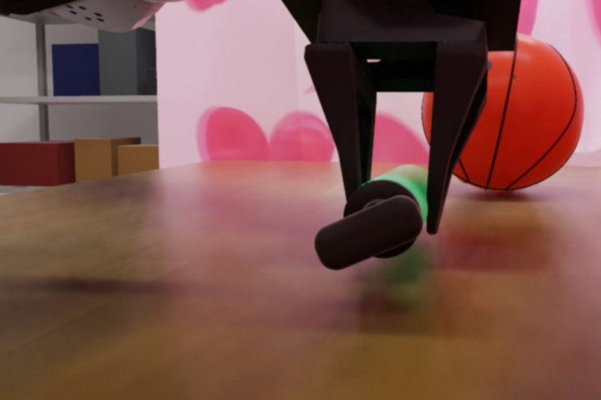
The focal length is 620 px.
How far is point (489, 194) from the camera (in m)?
0.490
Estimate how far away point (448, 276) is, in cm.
23.5
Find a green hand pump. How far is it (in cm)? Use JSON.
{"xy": [366, 227], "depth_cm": 19.4}
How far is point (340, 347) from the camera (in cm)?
16.2
